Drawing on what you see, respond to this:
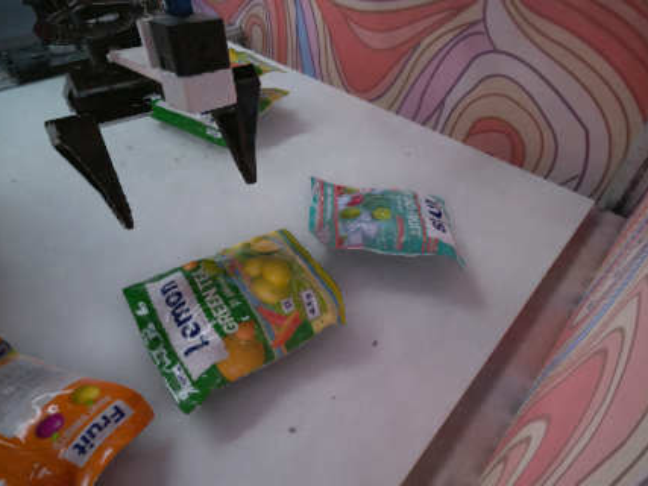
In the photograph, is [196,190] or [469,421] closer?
[469,421]

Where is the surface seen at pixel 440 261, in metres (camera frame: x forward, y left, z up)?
(0.438, -0.116, -0.019)

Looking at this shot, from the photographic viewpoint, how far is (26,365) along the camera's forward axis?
297 millimetres

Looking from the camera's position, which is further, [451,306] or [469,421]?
[451,306]

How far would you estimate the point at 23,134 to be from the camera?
1.843 ft

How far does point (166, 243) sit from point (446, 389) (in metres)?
0.285

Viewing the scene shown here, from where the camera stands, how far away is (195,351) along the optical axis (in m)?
0.311

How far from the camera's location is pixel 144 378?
33.3cm

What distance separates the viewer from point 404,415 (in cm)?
32.0

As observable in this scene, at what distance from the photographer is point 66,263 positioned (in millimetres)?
411

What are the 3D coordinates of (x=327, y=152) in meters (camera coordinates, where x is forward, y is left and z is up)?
(0.574, -0.005, 0.115)

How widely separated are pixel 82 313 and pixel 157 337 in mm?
83

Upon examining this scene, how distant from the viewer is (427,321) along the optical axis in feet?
1.259

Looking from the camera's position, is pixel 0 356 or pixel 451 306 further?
pixel 451 306

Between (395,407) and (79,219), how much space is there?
350 mm

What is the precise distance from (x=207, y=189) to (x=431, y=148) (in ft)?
0.979

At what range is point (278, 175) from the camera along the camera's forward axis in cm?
53.1
